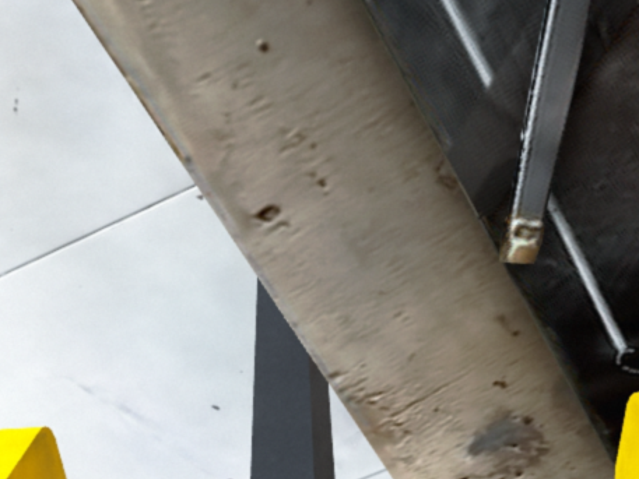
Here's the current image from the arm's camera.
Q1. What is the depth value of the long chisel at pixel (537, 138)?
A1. 9.0 inches

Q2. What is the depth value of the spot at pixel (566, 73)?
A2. 8.7 inches

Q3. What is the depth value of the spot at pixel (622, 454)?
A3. 3.8 inches

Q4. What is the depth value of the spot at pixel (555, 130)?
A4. 9.0 inches

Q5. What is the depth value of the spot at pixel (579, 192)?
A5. 9.4 inches

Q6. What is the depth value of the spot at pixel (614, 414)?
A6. 10.6 inches

